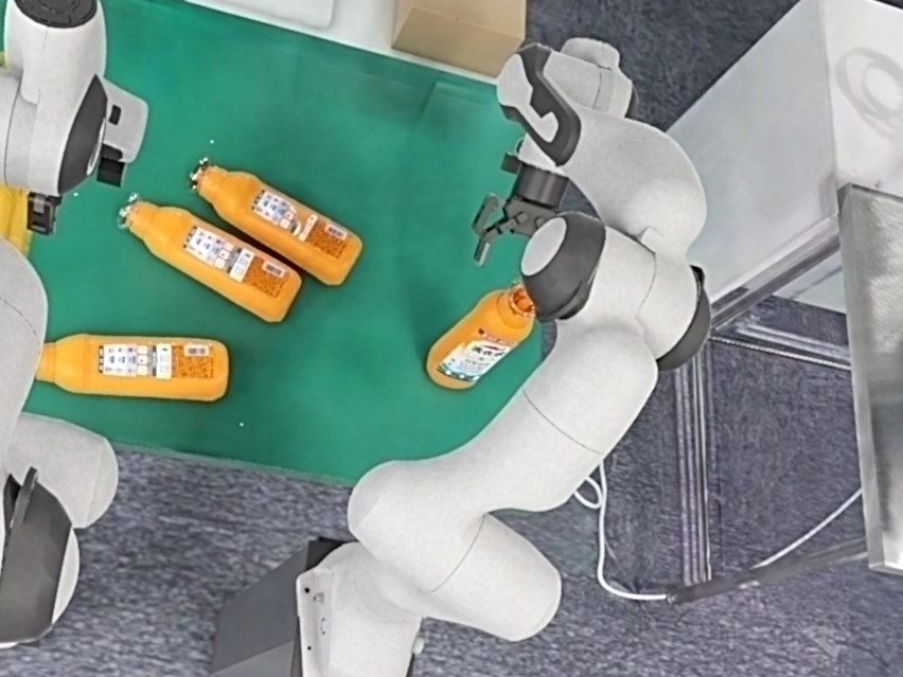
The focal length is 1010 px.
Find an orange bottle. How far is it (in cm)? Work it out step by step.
Pixel: (194, 368)
Endpoints: (130, 395), (134, 336)
Apparent size = sqrt((134 - 130)**2 + (395 - 336)**2) = 59 px
Physical size ~ 8.5 cm
Distance = focal length * physical size / apparent size = 1010 * 8.5 / 59 = 145.5 cm
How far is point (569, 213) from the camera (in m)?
1.02
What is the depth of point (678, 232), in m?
1.04
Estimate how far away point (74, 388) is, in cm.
142.3
